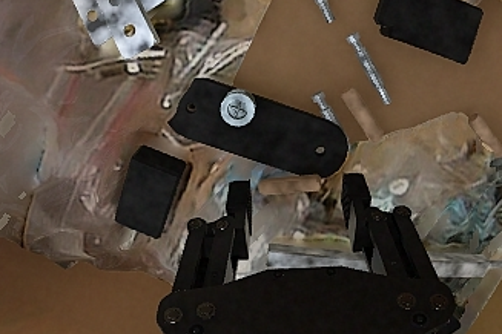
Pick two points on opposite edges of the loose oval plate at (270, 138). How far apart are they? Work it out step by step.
True size ≈ 8.2 cm
Edge pixels: (179, 102), (345, 157)
Size in the image = sqrt((345 - 179)^2 + (157 - 102)^2) = 175 px
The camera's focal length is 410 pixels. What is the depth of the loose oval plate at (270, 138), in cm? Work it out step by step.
Distance from the camera = focal length * true size / size in the image = 410 * 8.2 / 175 = 19.2 cm
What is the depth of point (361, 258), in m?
0.186
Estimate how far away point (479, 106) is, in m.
0.203
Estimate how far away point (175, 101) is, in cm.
18.4
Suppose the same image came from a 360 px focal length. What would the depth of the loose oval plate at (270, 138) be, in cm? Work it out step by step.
Distance from the camera = focal length * true size / size in the image = 360 * 8.2 / 175 = 16.9 cm
